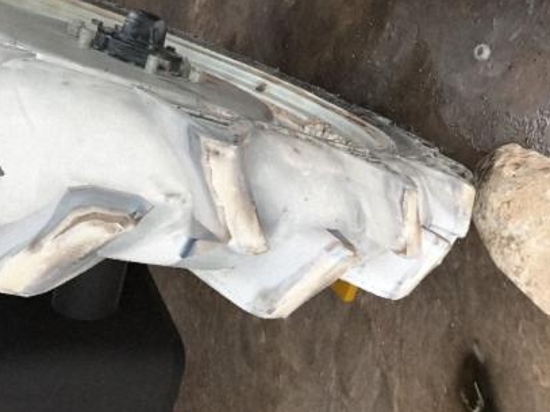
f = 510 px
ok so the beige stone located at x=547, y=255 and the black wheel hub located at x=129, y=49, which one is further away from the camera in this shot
black wheel hub

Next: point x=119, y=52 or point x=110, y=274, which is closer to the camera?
point x=119, y=52

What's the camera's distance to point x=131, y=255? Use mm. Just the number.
333

